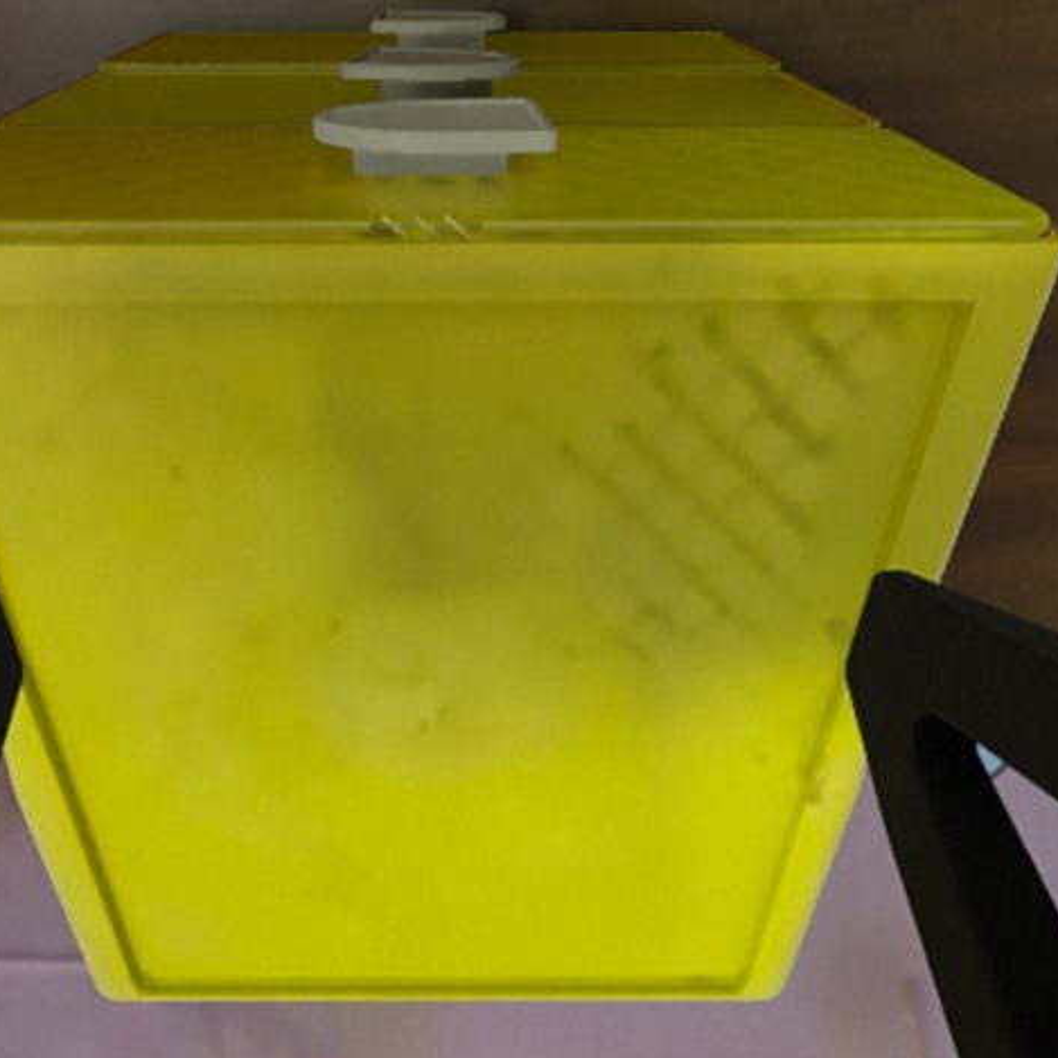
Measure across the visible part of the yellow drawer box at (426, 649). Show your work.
Real size ≈ 28.1 cm
Edge pixels: (426, 11), (426, 1001)
Apparent size = 1001 − 11 = 990 px
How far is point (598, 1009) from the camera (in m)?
0.350
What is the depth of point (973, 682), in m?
0.075
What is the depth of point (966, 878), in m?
0.078
